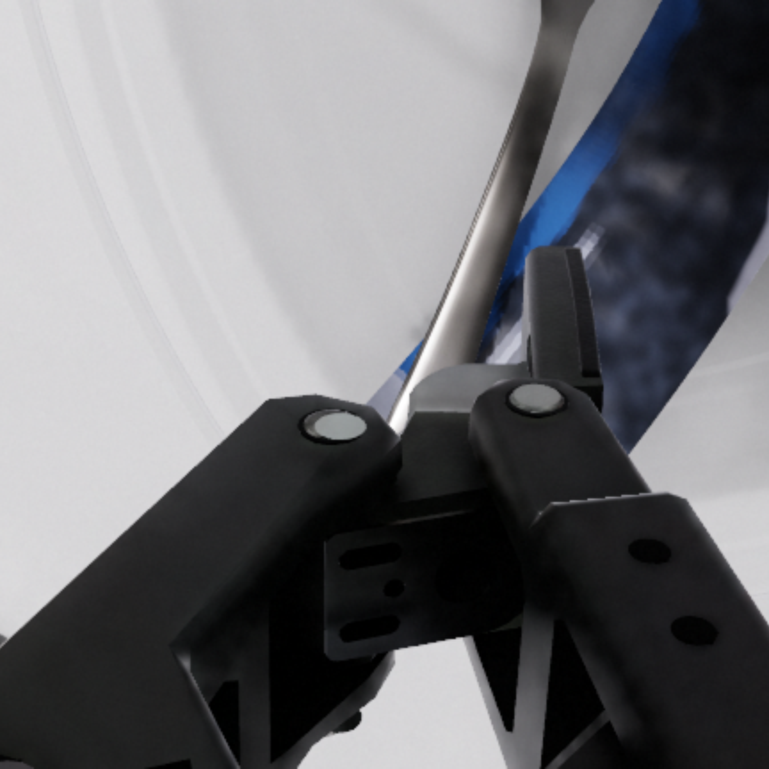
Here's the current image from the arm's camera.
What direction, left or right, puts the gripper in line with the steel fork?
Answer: left
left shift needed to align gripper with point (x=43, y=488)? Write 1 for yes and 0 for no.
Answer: 1
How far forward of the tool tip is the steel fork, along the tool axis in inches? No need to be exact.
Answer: 2 in
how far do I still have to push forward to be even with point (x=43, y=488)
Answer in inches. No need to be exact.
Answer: 4 in
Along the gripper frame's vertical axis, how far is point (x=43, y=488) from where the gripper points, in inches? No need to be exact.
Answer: down: 3 in
